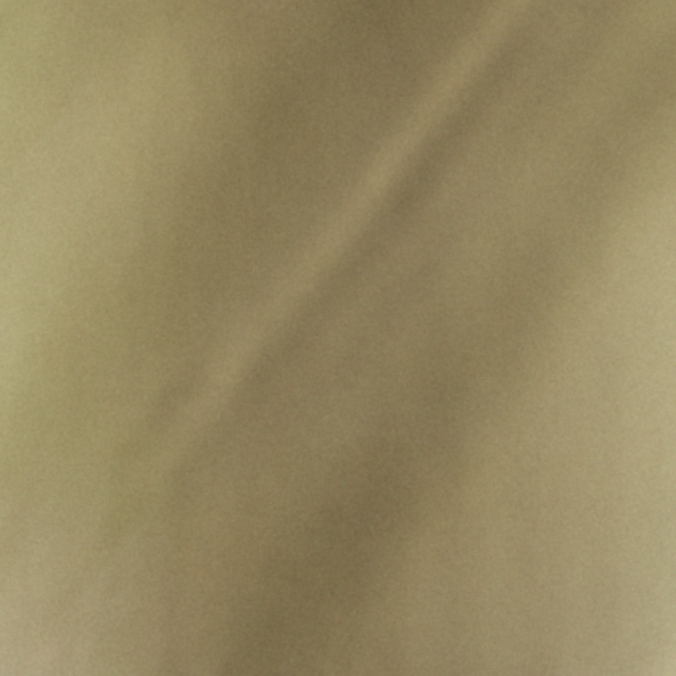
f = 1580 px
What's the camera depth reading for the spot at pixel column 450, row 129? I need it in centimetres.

15.1

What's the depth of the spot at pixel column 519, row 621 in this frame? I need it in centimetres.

13.6

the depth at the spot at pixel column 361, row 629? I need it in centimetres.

13.4

